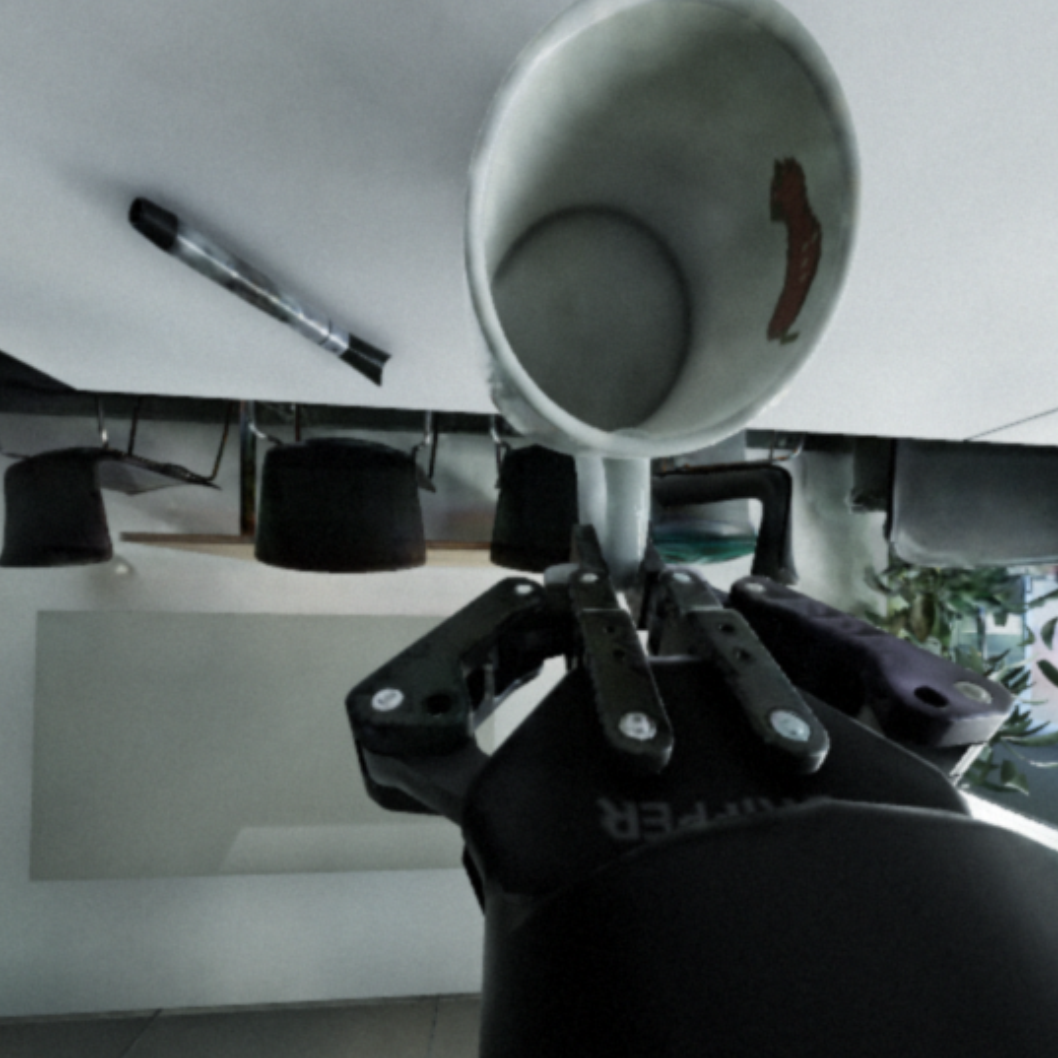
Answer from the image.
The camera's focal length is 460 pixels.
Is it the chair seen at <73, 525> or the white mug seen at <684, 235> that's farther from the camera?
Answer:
The chair.
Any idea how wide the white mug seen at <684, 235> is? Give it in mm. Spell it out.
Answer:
Eighty-five millimetres.
